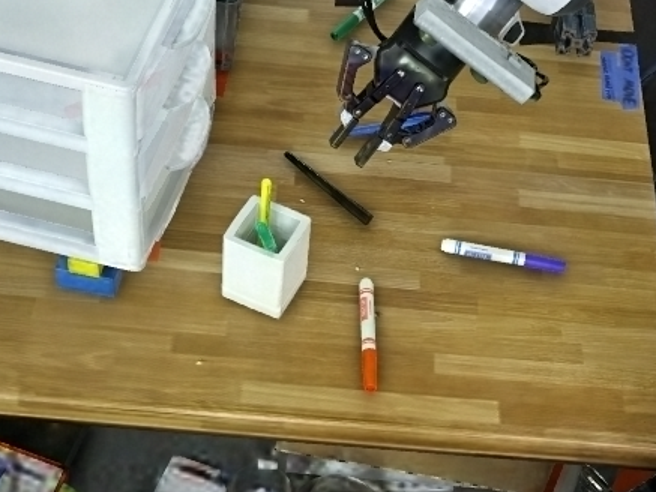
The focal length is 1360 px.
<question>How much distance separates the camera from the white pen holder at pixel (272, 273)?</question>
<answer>about 1.37 m</answer>
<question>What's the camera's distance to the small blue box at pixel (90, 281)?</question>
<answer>about 1.41 m</answer>
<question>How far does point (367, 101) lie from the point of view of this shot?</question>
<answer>about 1.34 m</answer>
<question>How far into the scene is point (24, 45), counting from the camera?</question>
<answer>about 1.22 m</answer>
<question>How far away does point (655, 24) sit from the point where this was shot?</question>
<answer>about 2.95 m</answer>
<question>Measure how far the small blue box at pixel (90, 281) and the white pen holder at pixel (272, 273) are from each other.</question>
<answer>about 0.19 m</answer>
